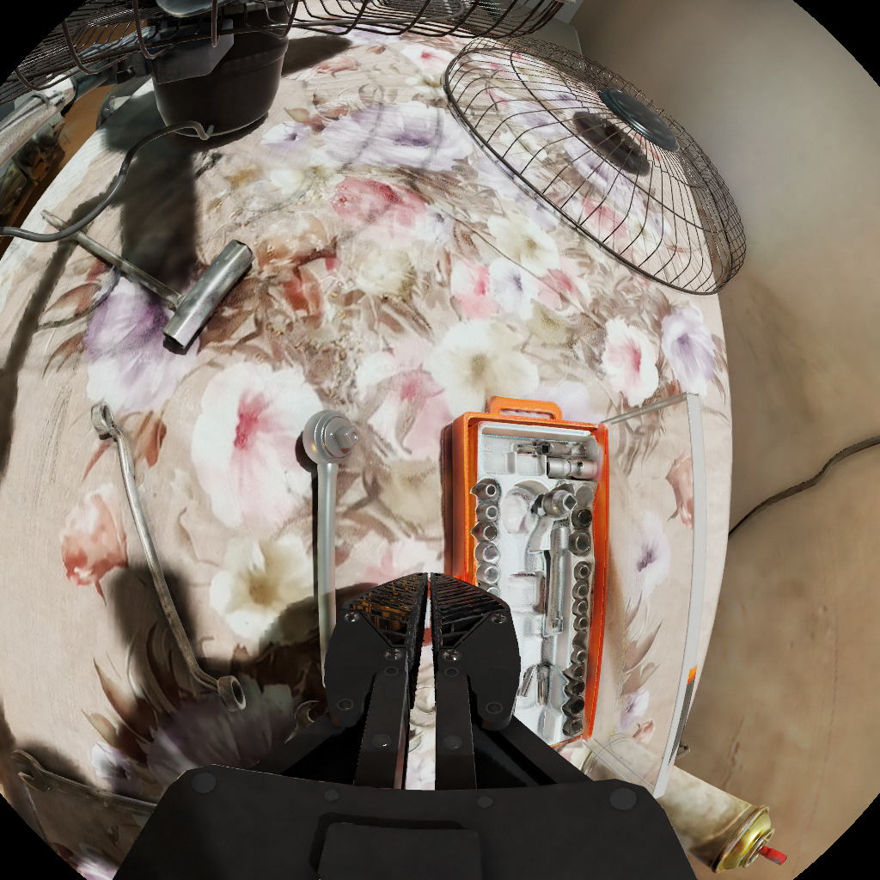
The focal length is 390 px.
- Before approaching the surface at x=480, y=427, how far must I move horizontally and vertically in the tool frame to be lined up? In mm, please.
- right 30 mm; up 64 mm
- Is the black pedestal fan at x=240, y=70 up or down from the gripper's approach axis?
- up
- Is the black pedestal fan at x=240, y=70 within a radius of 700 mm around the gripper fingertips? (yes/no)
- yes
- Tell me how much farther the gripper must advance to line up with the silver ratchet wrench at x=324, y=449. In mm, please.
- 40 mm
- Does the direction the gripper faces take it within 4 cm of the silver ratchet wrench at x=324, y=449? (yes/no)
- no
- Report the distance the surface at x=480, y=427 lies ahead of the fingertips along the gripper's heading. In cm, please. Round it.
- 7 cm
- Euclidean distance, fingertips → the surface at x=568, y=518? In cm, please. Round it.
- 12 cm
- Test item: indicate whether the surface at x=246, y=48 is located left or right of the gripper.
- left
